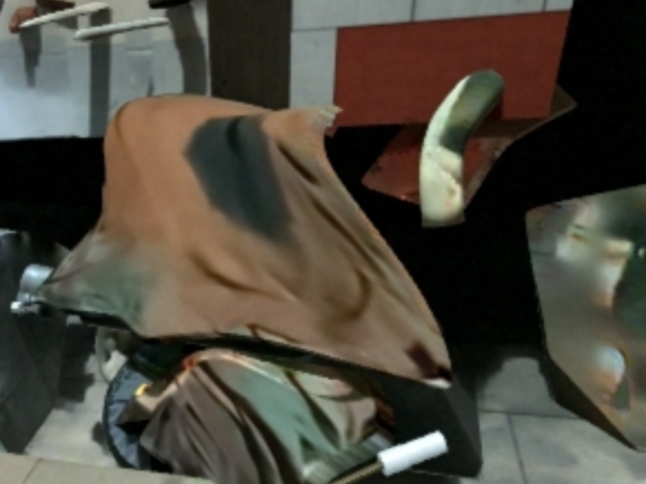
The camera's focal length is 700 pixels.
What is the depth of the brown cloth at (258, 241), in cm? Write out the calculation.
Actual span ≈ 18.4 cm
Edges: (244, 339), (278, 111)
Span in pixels = √((278 - 244)² + (339 - 111)²) = 231 px
Depth = focal length × actual span / span in pixels = 700 × 18.4 / 231 = 55.8 cm
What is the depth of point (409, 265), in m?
1.225
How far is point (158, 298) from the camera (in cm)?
61.2
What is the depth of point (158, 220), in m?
0.618
